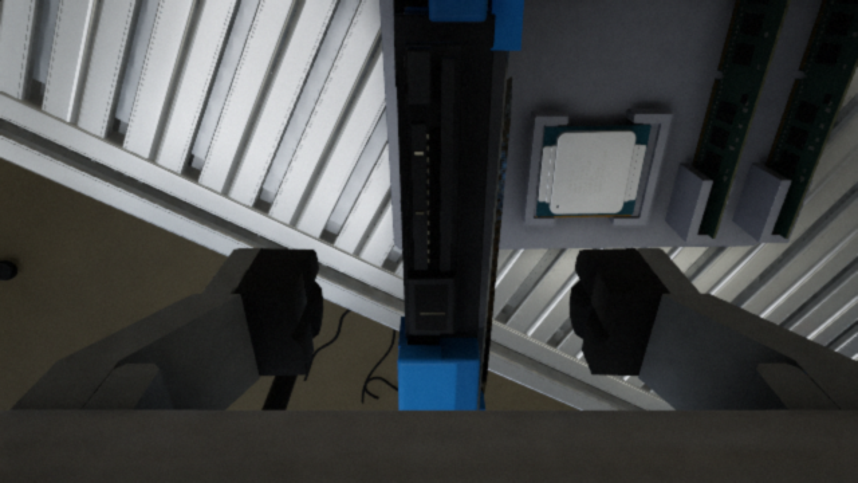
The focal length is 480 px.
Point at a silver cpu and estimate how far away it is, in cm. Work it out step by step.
Pixel: (610, 152)
Edges: (540, 171), (642, 171)
Size in pixels = 642 - 540 = 102 px
Physical size ≈ 5.1 cm
Depth = focal length * physical size / size in pixels = 480 * 5.1 / 102 = 24.0 cm
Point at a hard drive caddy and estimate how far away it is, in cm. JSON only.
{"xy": [455, 134], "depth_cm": 8.2}
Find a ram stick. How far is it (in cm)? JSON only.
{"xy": [831, 28], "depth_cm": 20.6}
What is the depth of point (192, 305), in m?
0.072
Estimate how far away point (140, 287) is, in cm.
128.5
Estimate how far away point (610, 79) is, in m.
0.229
